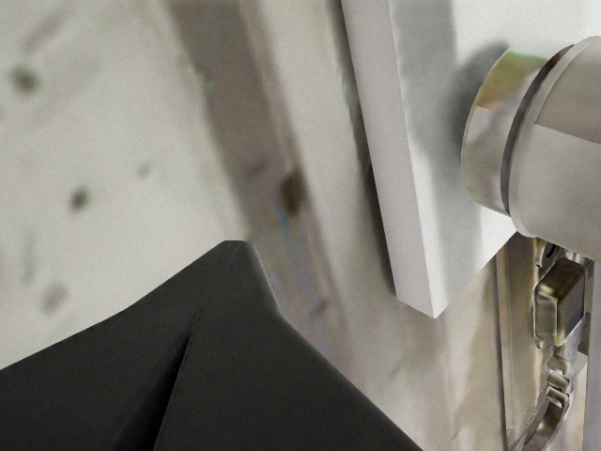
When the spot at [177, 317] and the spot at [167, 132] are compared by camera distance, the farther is the spot at [167, 132].
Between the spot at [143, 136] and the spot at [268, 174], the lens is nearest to the spot at [143, 136].
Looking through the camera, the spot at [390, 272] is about 25.3 centimetres away.
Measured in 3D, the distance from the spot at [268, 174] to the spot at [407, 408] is 14.2 centimetres.
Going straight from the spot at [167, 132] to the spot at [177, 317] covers 10.3 centimetres.
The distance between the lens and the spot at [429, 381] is 30.5 centimetres.
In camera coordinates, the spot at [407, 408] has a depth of 29.9 centimetres.
